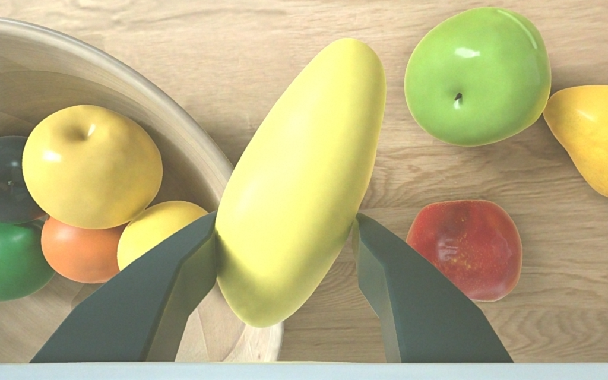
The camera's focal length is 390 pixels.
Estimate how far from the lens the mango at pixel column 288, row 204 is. About 13.0 centimeters.
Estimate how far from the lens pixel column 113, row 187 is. About 22.5 centimeters.
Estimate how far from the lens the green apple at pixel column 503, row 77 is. About 20.0 centimeters.
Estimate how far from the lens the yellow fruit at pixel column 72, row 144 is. About 21.9 centimeters.
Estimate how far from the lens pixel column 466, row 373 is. About 6.6 centimeters.
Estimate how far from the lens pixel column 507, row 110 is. About 20.7 centimeters.
